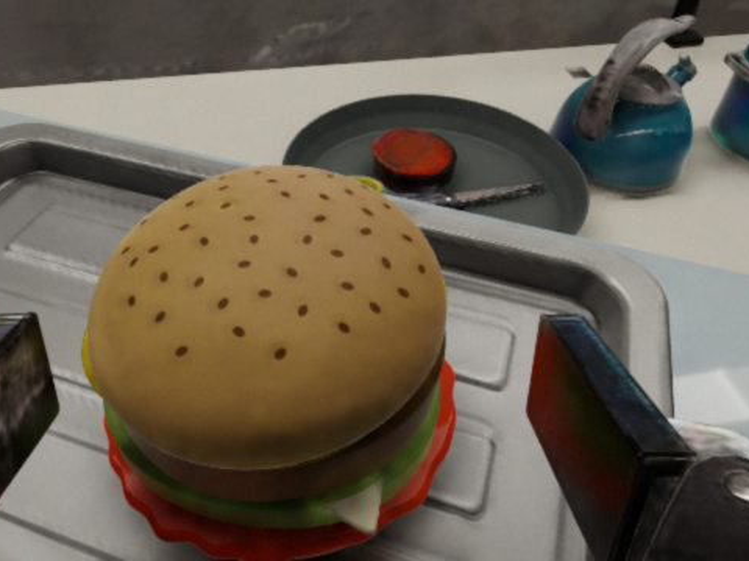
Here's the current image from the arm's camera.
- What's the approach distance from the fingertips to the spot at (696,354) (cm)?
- Around 2.7 cm to go.
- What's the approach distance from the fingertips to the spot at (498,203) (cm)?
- Around 38.9 cm to go.
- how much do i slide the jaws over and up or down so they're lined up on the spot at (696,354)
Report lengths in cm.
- Go 10.0 cm right and 2.3 cm down.
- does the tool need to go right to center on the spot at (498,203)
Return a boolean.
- true
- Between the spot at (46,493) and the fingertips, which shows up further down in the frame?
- In the frame, the spot at (46,493) appears further down.
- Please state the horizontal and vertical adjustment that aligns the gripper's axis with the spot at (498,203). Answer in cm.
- It's 15.0 cm right and 9.7 cm down in the gripper's frame.
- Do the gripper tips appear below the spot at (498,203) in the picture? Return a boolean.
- True.
